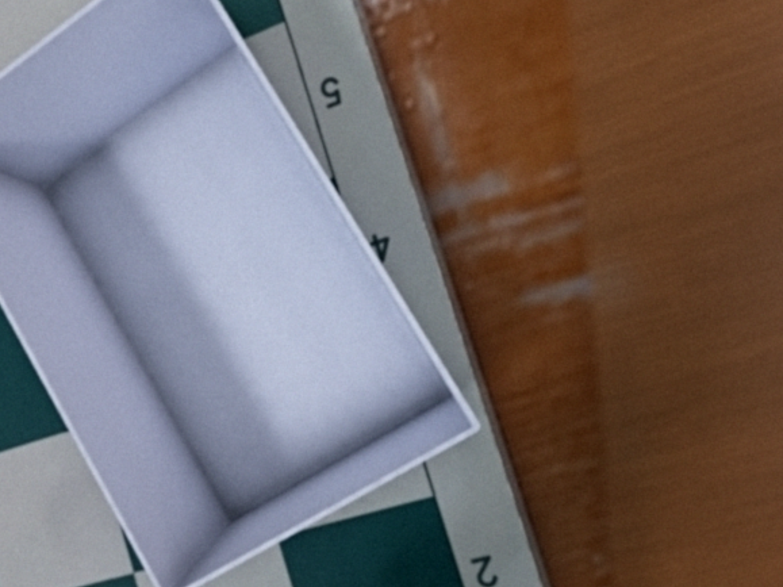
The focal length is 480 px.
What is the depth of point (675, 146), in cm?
15.4
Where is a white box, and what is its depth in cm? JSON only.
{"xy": [227, 448], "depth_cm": 17.1}
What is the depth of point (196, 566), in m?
0.138
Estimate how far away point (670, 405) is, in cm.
15.4
